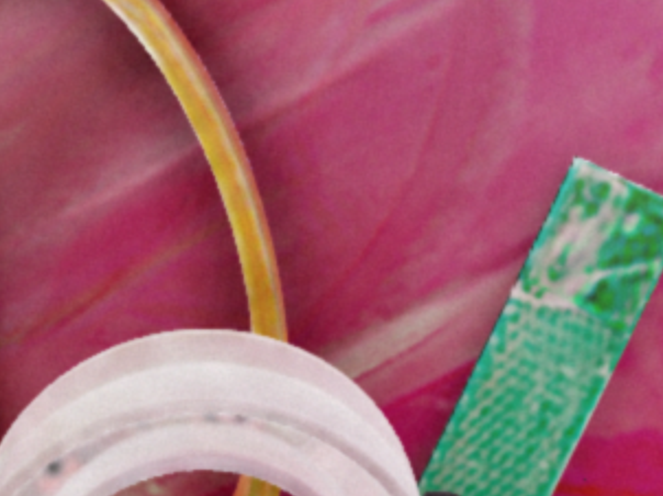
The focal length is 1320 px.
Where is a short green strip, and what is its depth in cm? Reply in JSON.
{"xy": [512, 400], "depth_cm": 15.7}
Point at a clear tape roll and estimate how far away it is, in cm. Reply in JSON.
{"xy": [246, 407], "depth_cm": 9.7}
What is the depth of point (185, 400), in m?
0.097
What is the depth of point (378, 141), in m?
0.153
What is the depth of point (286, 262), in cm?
15.6
